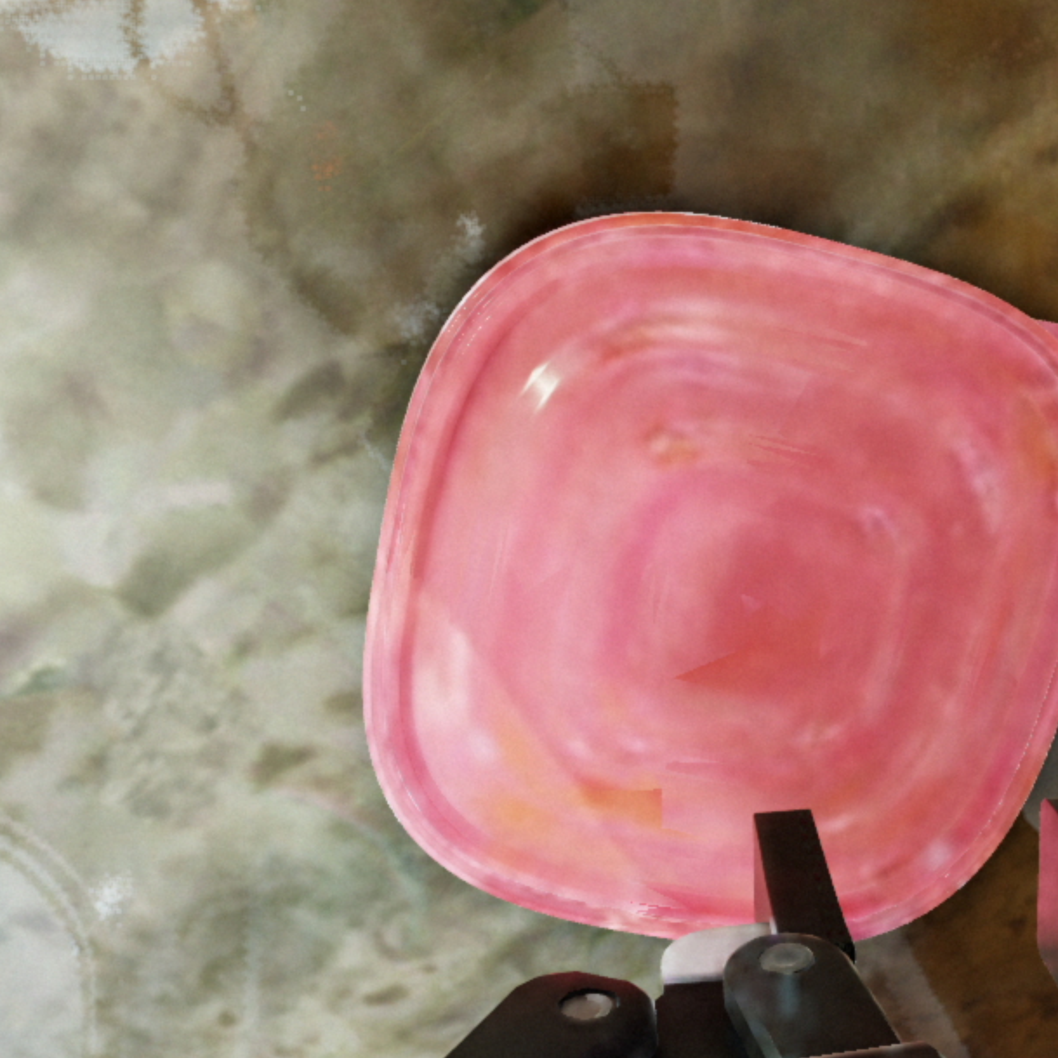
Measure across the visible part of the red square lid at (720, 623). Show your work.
Physical span ≈ 15.7 cm
Edge pixels: (629, 932), (833, 241)
Span in pixels = sqrt((833 - 629)^2 + (932 - 241)^2) = 720 px
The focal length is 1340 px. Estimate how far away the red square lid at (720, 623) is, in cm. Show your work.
Distance from the camera = focal length * physical span / span in pixels = 1340 * 15.7 / 720 = 29.2 cm
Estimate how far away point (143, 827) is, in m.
0.301
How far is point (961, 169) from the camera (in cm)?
27.3
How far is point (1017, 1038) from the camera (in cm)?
35.4
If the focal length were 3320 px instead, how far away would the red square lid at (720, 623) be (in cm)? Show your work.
Distance from the camera = focal length * physical span / span in pixels = 3320 * 15.7 / 720 = 72.4 cm
